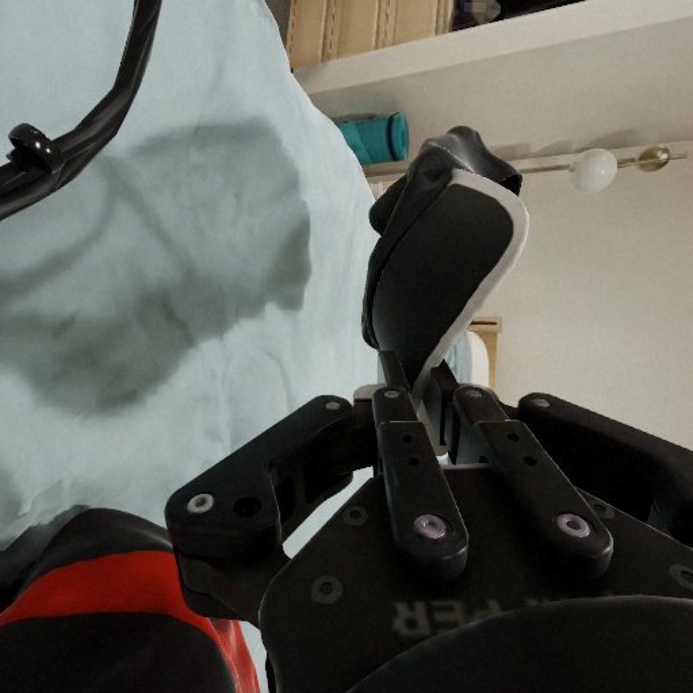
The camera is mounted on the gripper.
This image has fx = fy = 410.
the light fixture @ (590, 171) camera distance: 152.2 cm
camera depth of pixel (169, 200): 29.3 cm
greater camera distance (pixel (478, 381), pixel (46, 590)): Pixel (478, 381)
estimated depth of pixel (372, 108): 177.3 cm
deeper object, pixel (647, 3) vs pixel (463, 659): Pixel (647, 3)
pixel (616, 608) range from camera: 3.8 cm
